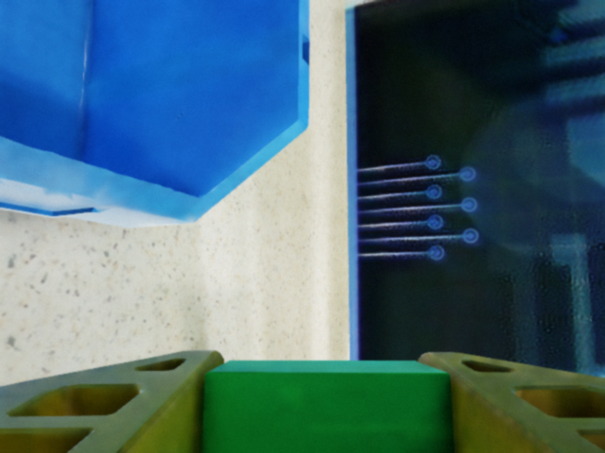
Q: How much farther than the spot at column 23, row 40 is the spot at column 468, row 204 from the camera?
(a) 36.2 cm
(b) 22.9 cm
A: a
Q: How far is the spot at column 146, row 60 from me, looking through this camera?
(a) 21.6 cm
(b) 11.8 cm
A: a
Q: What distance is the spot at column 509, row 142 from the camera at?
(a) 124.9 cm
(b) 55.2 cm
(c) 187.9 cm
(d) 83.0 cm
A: b
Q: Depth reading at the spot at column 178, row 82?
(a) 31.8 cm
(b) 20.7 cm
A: b
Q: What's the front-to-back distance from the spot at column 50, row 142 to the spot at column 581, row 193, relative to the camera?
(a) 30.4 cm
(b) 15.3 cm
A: a
